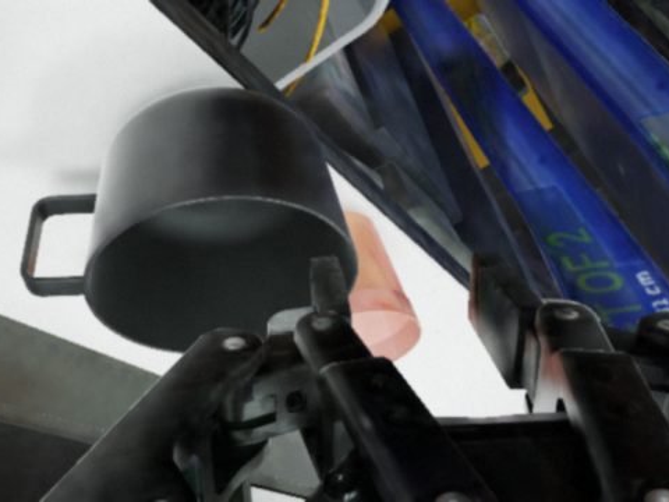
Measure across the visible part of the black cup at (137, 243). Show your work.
Physical size ≈ 14.5 cm
Opposite edges: (23, 282), (331, 179)
Size in pixels = √((331 - 23)² + (282 - 179)²) = 325 px
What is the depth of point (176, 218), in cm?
35.7
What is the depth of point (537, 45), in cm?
89.5
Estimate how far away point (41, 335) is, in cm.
44.1
